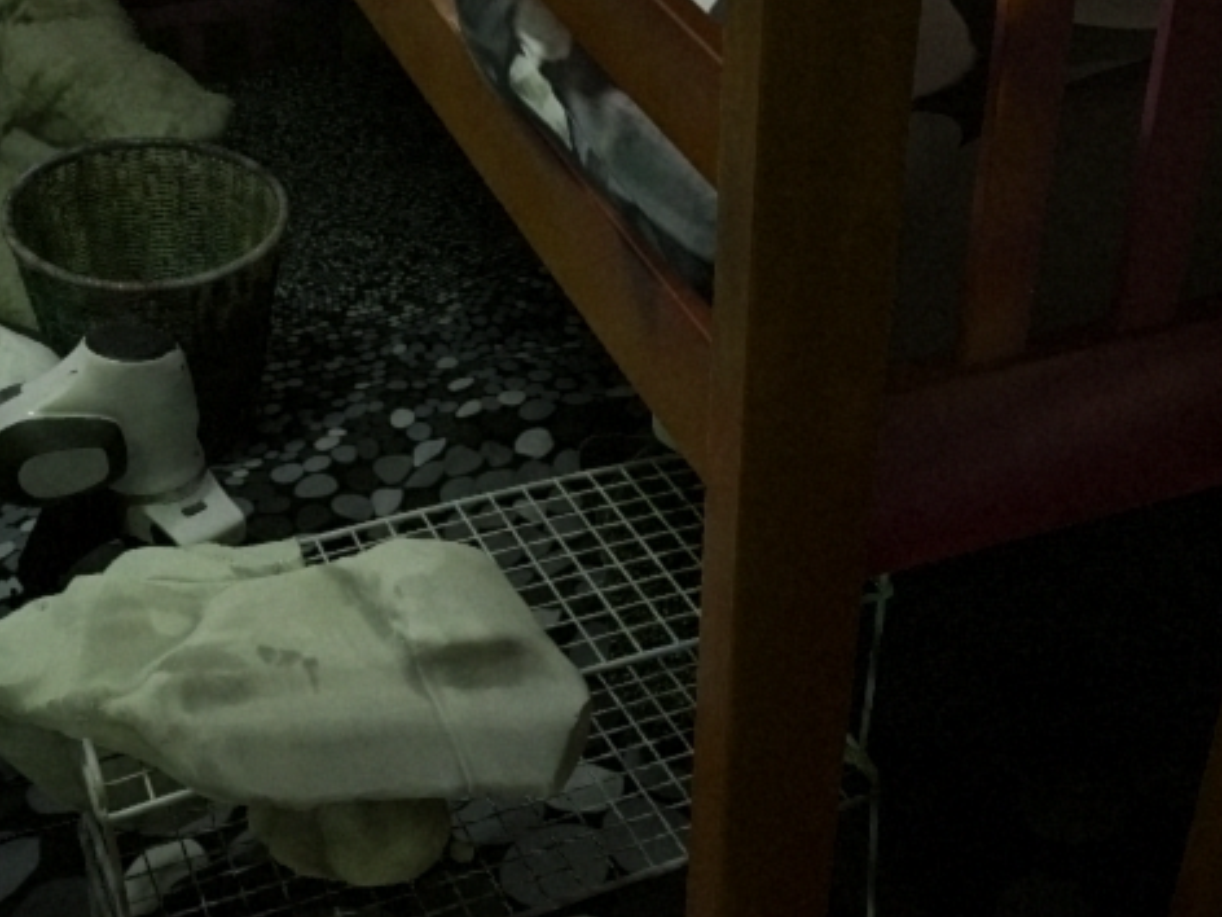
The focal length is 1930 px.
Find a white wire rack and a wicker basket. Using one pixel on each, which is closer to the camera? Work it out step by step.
White wire rack: at (89, 830), depth ≈ 142.2 cm
Wicker basket: at (226, 296), depth ≈ 192.4 cm
Compare the depths: 142.2 < 192.4
Answer: white wire rack
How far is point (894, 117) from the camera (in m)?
0.842
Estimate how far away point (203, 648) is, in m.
1.188
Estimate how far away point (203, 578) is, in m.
1.323
